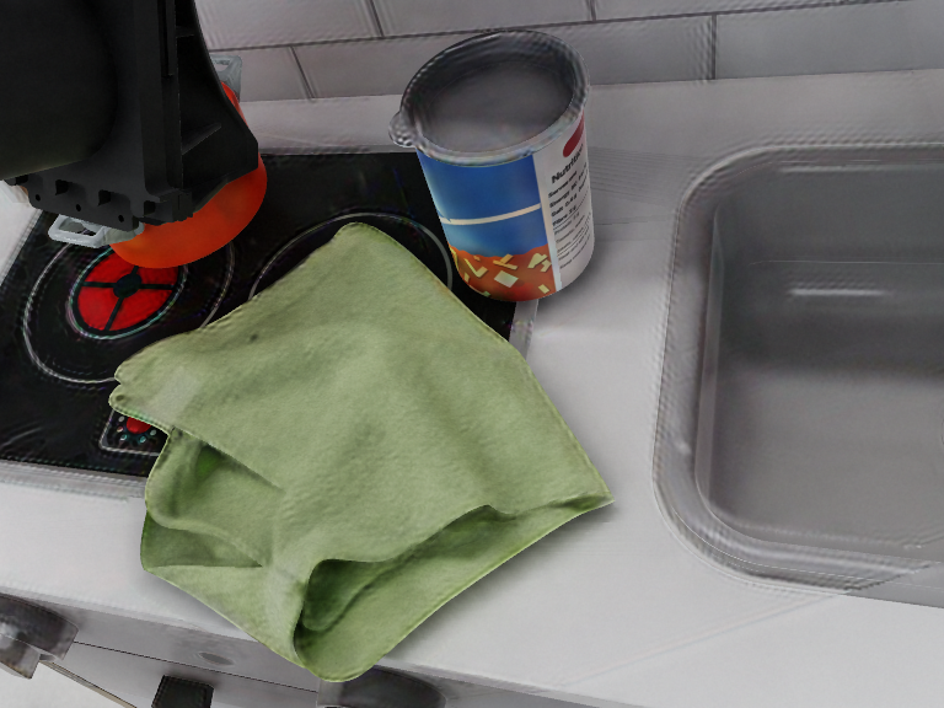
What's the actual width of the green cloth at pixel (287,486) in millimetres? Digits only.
155

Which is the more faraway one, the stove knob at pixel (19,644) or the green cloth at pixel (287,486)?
stove knob

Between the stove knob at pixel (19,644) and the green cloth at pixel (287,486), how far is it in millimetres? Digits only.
174

